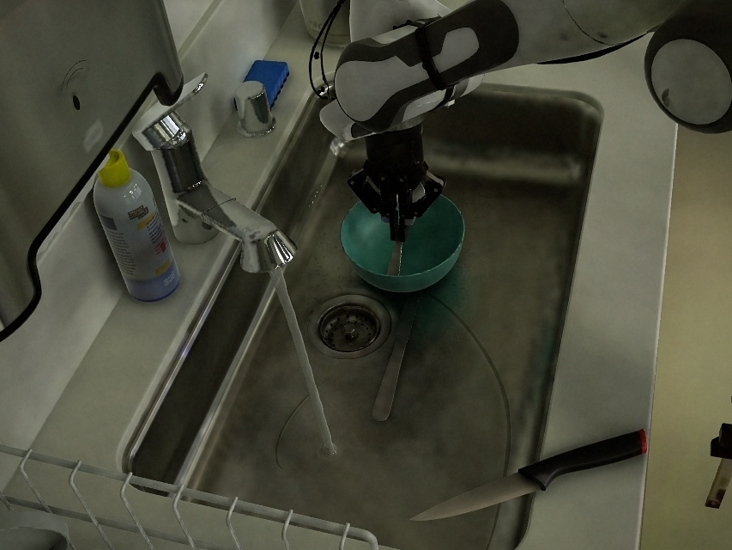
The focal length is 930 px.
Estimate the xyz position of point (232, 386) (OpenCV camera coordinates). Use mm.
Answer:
(-170, 141, 1175)

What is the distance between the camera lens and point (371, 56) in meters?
0.946

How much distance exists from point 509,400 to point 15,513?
59.7 centimetres

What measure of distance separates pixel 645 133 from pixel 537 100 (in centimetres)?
17.2

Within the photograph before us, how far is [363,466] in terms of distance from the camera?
1.091 m

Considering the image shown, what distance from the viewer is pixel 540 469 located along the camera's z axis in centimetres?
88.9

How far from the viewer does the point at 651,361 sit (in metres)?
0.983

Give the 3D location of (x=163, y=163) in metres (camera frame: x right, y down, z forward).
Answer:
(-0.235, -0.129, 1.076)

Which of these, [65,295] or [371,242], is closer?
[65,295]

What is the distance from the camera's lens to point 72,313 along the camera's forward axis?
3.348 feet

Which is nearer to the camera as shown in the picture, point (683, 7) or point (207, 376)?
point (683, 7)

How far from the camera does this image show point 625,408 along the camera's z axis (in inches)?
37.25

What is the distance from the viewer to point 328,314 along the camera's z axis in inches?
50.11

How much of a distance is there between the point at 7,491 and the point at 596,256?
69.8cm

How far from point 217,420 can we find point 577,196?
606 millimetres

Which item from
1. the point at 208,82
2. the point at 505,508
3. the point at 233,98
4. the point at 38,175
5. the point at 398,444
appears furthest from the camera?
the point at 233,98

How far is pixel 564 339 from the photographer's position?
1.014m
